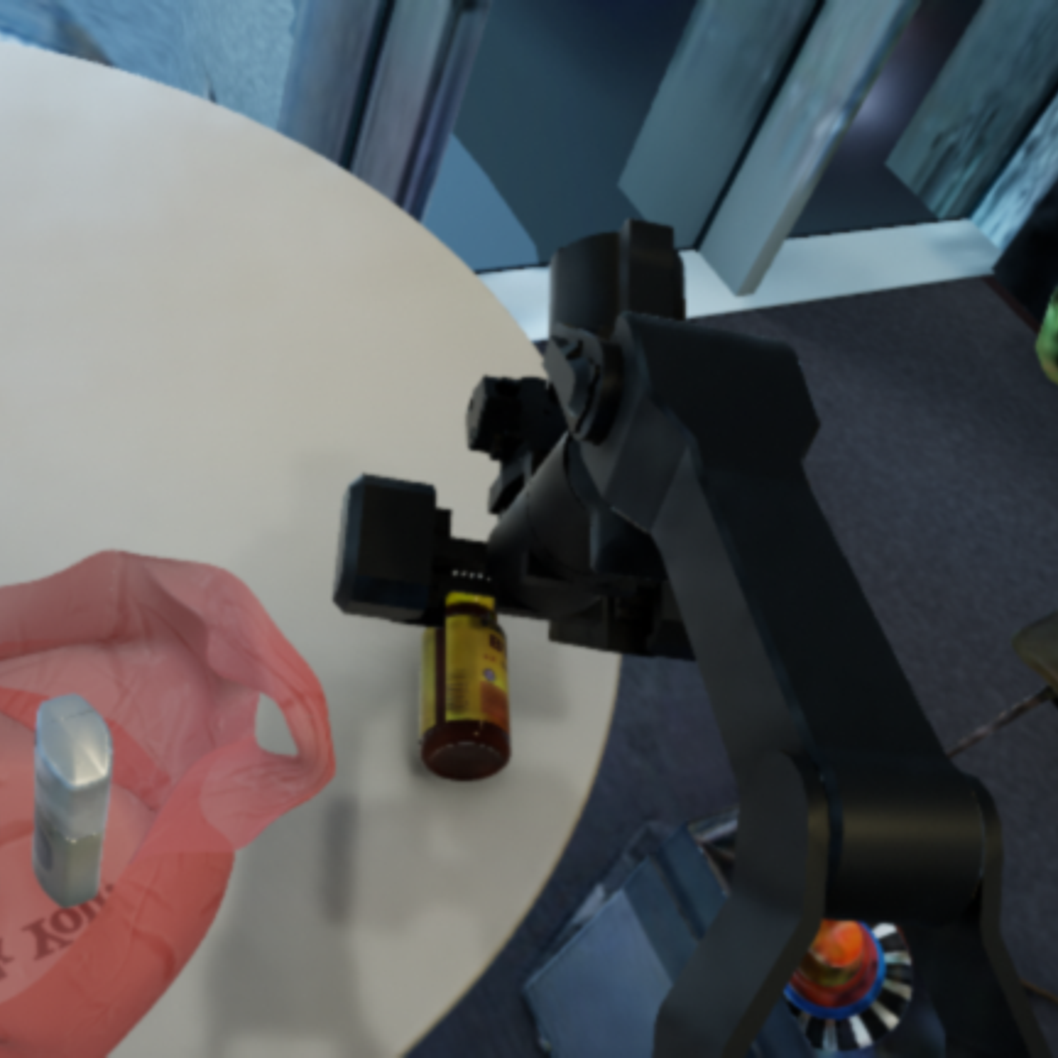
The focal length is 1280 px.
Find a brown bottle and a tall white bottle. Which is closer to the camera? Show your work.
Brown bottle: pixel (459, 753), depth ≈ 68.4 cm
Tall white bottle: pixel (69, 865), depth ≈ 56.9 cm
Depths: 56.9 < 68.4
Closer to the camera: tall white bottle
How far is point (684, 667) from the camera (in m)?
2.217
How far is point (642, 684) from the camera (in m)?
2.167
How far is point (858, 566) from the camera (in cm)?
250.8
